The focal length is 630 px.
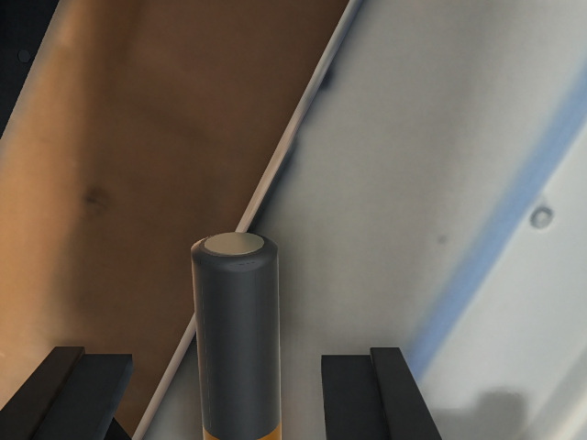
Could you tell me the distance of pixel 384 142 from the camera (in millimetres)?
102

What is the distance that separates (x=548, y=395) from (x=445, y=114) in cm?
6.1

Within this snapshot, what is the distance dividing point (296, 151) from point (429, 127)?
0.071ft

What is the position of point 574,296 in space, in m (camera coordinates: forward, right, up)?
(0.116, 0.052, -0.014)

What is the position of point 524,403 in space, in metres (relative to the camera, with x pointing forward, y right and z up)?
(0.123, 0.045, -0.036)

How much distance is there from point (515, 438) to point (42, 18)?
58.3 cm

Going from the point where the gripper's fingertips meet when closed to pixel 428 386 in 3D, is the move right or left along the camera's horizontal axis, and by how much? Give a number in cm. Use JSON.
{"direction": "right", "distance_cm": 3.6}

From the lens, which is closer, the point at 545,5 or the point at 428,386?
the point at 545,5

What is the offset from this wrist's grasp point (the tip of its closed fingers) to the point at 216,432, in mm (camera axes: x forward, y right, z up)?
(7, -3, -5)

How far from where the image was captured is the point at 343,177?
103 millimetres

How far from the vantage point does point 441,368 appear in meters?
0.120

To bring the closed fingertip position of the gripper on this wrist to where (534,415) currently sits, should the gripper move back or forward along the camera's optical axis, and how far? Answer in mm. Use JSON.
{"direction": "forward", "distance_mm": 25}

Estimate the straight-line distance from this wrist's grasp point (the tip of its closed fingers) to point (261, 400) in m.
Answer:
0.007

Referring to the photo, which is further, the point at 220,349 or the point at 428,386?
the point at 428,386

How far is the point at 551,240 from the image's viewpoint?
112mm

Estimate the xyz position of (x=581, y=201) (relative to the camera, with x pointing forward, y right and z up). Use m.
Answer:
(0.109, 0.050, 0.003)

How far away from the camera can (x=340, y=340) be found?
113 millimetres

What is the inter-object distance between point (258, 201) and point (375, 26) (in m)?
0.033

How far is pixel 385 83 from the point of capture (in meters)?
0.099

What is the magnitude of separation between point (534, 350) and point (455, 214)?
34mm

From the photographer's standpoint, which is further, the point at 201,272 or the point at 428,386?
the point at 428,386

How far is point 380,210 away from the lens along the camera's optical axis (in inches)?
4.15

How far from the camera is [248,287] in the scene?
0.096 metres

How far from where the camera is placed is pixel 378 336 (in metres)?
0.113
